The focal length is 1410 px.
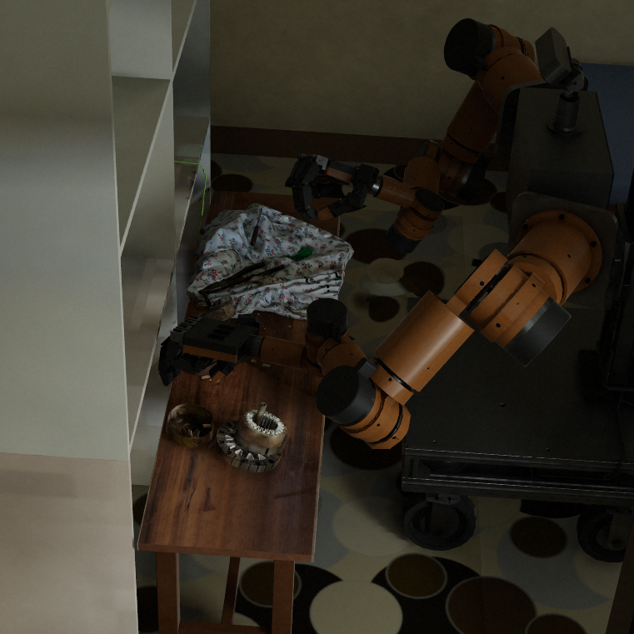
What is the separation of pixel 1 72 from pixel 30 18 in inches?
3.99

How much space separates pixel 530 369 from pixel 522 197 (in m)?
0.650

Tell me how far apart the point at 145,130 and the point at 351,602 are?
46.98 inches

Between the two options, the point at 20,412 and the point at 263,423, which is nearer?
the point at 20,412

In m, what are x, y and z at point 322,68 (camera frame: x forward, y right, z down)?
(4.522, 0.019, -0.794)

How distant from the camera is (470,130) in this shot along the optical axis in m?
3.343

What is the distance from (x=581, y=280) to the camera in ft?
8.752

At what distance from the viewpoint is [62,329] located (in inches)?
93.13

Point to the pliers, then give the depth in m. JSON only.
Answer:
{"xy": [216, 287], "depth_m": 3.275}

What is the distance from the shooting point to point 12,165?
218.1cm

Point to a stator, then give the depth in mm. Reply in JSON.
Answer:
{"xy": [272, 424], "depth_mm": 2825}

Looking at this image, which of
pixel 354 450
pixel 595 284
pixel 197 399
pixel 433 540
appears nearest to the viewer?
pixel 595 284

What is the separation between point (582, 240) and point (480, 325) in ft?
1.006

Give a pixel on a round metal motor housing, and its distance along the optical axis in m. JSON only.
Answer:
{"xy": [174, 431], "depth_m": 2.886}

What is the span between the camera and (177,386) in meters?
3.023

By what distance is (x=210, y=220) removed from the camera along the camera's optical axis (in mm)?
3528

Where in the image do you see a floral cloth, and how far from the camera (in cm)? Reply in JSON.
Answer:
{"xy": [284, 243], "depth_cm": 339.1}

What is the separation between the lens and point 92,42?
2051 millimetres

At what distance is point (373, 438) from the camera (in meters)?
2.497

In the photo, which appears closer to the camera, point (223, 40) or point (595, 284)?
point (595, 284)

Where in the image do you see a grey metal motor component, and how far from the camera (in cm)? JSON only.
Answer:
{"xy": [235, 452], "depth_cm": 279.8}

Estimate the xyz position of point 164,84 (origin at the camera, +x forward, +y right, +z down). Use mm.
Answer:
(2759, -298, -454)
